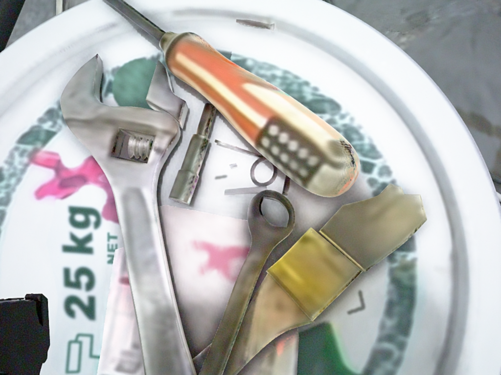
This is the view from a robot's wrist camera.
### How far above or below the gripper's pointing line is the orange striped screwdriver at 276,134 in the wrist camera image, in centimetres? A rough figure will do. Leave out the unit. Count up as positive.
2

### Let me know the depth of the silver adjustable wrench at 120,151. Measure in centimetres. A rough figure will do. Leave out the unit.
25

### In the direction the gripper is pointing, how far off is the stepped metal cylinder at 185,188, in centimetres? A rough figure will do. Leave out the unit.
17

